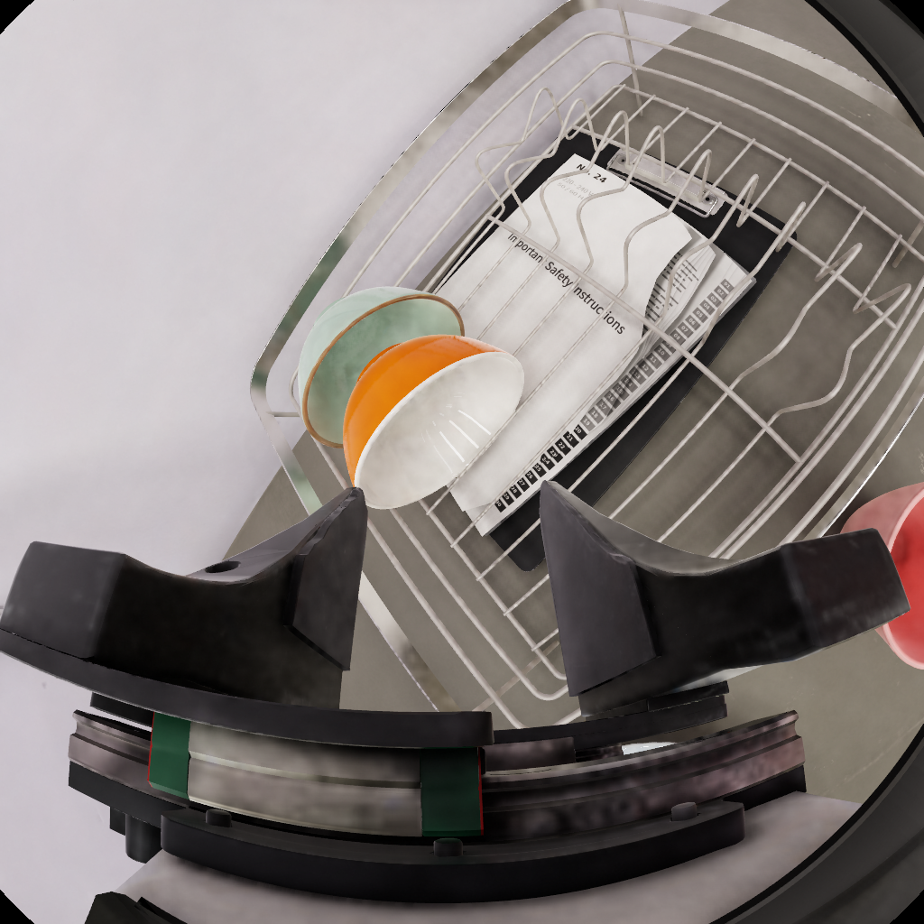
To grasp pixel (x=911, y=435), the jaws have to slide right.
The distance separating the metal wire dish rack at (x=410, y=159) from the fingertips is 232 millimeters.
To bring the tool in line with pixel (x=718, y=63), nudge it right.
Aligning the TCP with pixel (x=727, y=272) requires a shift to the right.
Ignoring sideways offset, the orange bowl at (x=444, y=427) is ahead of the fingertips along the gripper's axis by 117 millimeters.
